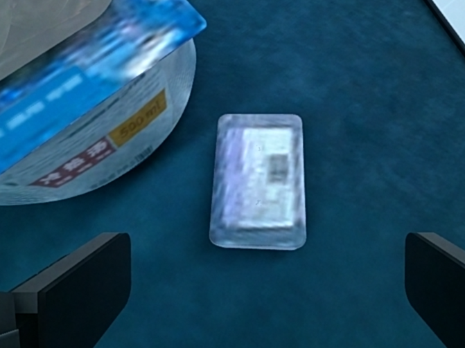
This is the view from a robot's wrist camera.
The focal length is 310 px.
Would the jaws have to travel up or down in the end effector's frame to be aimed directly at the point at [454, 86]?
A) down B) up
B)
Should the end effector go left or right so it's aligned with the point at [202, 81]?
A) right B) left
B)
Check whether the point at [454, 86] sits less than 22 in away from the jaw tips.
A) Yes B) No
A)
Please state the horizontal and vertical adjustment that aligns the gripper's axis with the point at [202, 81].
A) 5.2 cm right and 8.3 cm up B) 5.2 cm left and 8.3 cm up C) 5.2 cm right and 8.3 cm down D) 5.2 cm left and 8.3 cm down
B)
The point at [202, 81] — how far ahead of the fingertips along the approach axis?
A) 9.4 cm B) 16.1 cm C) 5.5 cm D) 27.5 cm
B)
